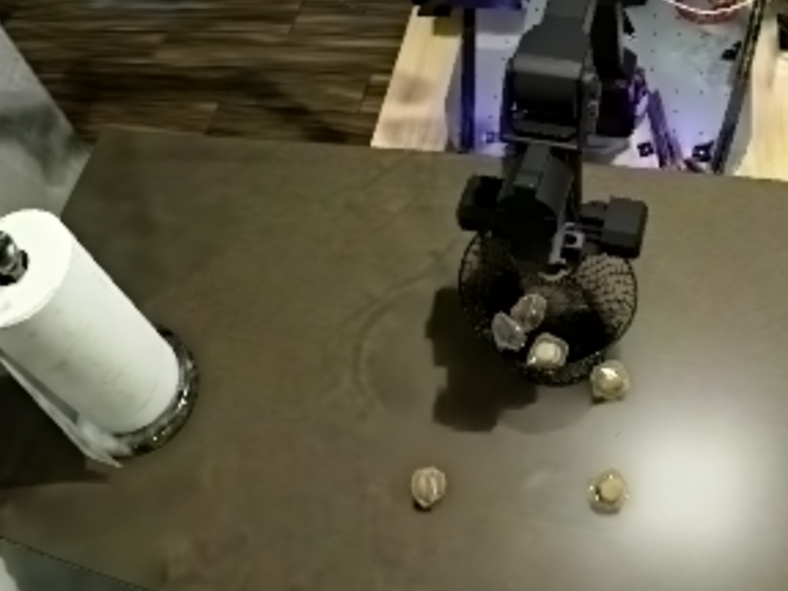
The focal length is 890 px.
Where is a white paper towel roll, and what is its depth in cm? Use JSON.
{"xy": [50, 309], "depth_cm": 83.5}
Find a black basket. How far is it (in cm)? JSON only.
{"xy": [536, 377], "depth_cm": 91.6}
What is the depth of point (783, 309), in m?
0.899
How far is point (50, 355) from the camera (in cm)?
87.9
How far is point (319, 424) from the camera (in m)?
1.003
